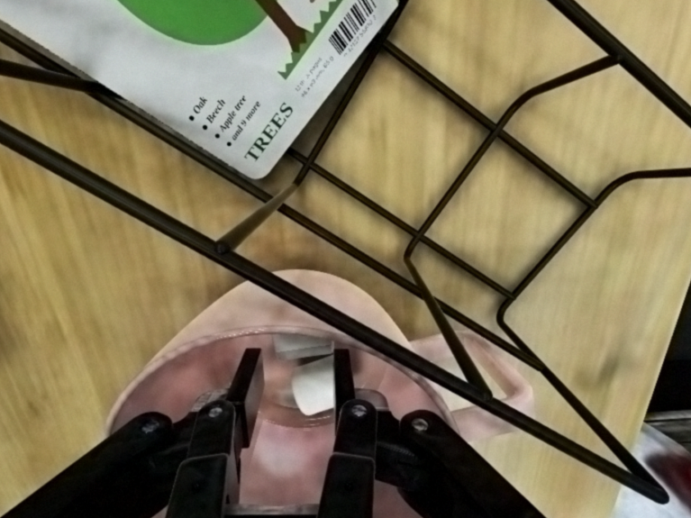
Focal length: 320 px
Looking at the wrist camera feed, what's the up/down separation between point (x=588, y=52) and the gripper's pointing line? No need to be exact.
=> 0.14 metres up
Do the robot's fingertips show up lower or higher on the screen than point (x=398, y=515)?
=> higher
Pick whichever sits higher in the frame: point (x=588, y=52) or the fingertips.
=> point (x=588, y=52)
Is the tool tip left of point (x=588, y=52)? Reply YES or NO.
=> YES
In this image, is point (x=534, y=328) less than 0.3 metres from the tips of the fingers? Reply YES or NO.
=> YES
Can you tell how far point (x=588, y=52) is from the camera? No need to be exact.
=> 0.15 metres
